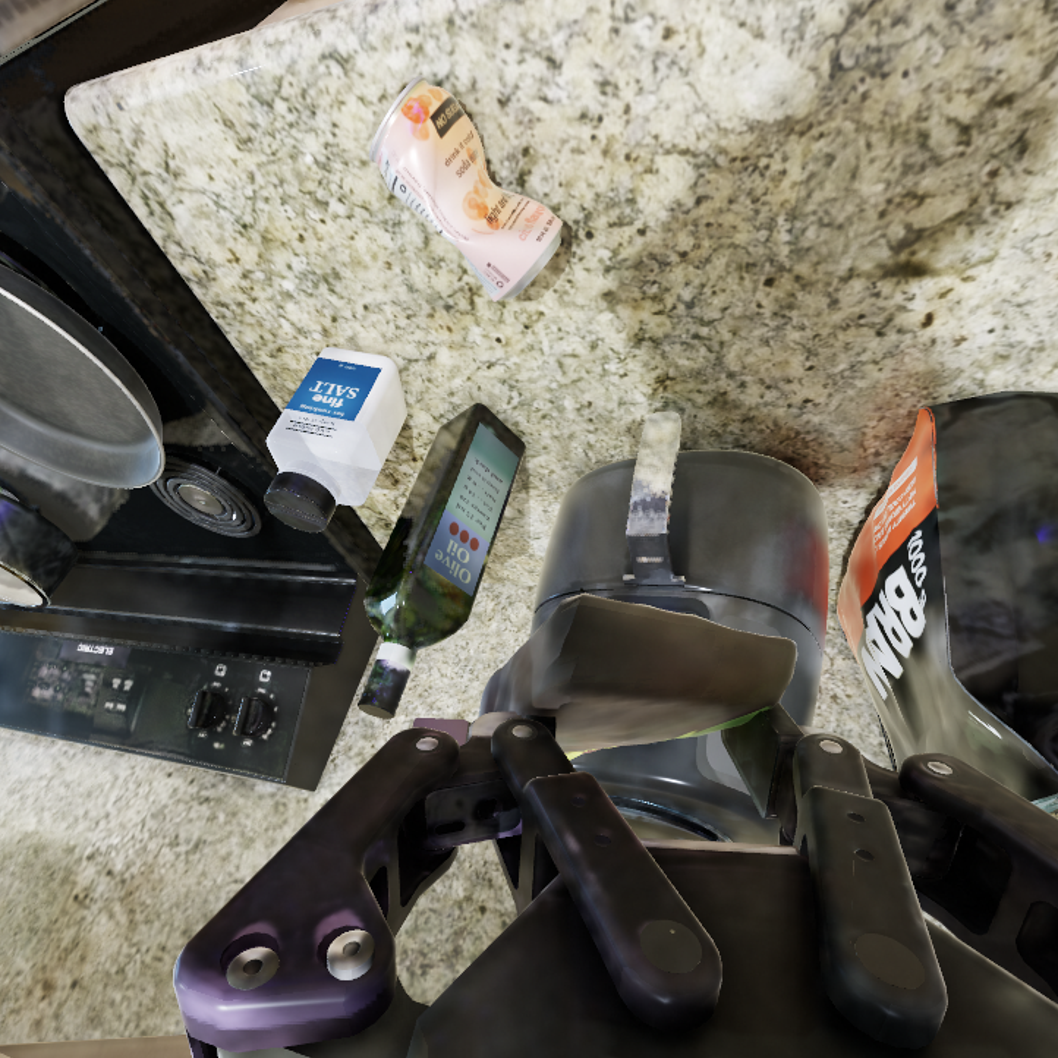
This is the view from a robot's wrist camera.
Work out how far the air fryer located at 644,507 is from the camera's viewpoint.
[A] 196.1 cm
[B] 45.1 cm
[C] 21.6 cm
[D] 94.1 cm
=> B
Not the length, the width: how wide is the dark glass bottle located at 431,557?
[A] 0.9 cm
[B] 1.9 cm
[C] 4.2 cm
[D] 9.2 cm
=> D
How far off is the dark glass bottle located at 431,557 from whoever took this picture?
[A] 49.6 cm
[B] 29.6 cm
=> A
